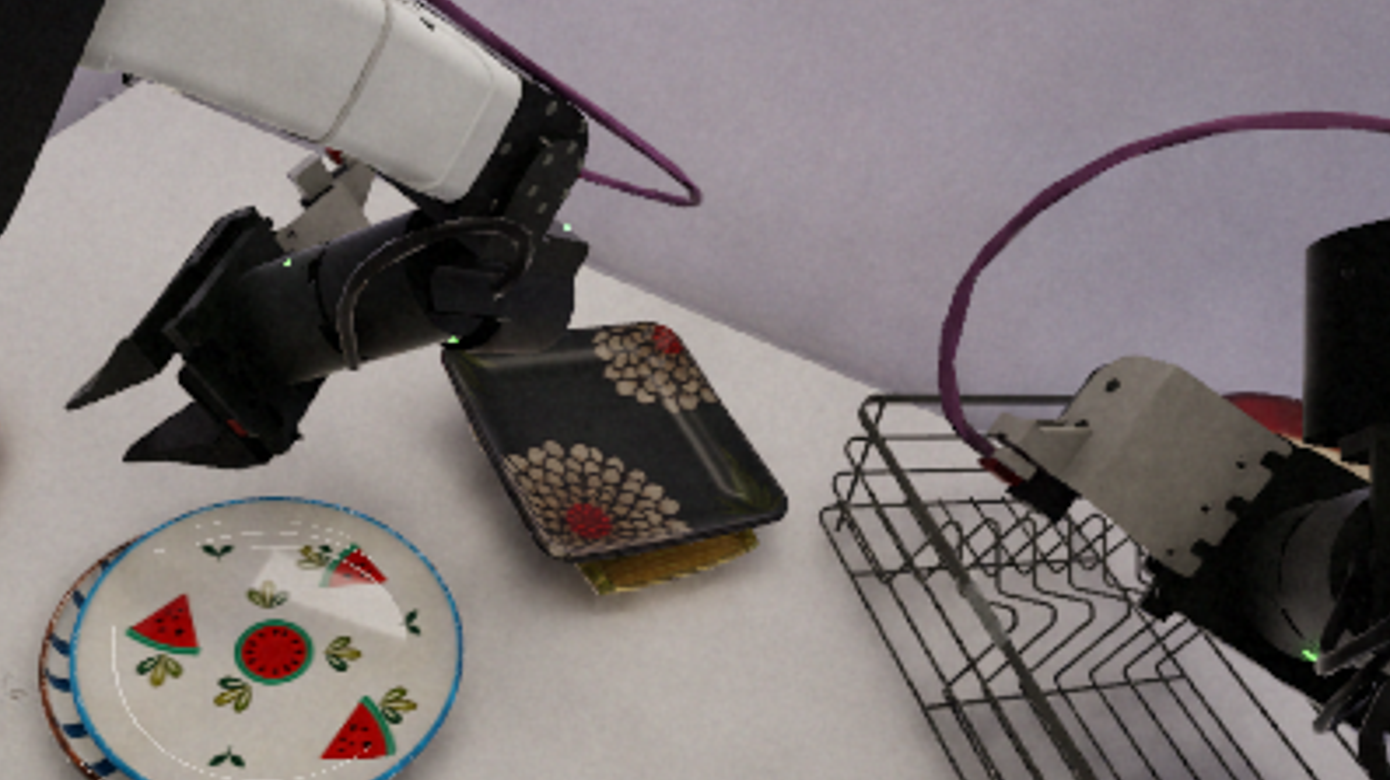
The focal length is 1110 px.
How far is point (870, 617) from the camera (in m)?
0.760
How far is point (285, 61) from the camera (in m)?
0.332
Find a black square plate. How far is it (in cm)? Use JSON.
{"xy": [649, 452], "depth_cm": 76.3}
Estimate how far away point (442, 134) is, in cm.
39.6
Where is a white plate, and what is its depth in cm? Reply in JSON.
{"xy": [281, 624], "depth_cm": 61.1}
